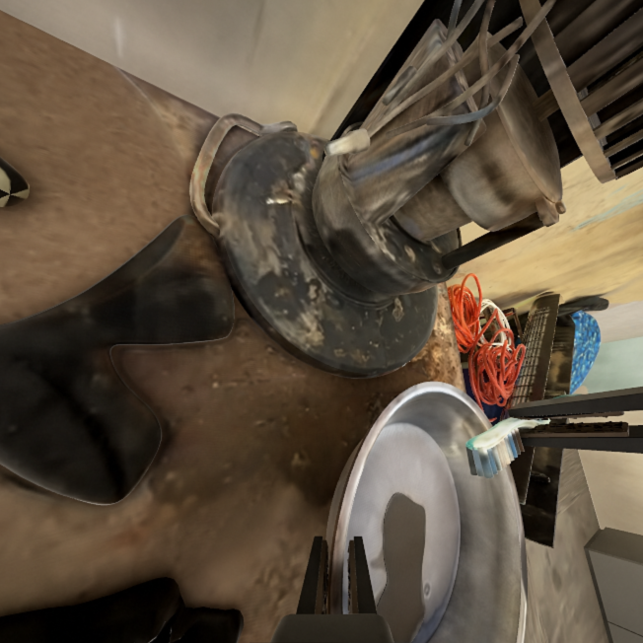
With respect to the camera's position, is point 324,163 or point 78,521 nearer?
point 78,521

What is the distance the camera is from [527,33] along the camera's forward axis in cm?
9.6

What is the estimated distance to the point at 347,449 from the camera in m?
0.203

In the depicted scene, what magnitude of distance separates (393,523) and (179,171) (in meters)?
0.280

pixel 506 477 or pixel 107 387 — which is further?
pixel 506 477

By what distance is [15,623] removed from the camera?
108 mm

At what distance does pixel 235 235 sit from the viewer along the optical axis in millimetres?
193

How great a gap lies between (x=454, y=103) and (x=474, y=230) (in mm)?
460

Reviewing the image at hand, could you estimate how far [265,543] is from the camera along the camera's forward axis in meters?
0.159

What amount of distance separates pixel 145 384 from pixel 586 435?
227 mm

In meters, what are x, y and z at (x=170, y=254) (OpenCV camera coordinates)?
(-0.089, -0.038, 0.175)

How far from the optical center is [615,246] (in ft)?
1.878

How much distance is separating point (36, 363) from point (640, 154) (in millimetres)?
261

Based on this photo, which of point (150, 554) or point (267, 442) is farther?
point (267, 442)

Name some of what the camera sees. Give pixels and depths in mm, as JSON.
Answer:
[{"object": "red-orange cord coil", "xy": [476, 376], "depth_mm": 550}, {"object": "bent grey-brown strand", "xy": [213, 228], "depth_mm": 193}]

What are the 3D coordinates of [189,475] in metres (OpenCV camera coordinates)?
(-0.071, 0.085, 0.152)

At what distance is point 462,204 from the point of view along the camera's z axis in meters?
0.144

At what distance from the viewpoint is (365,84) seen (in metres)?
0.269
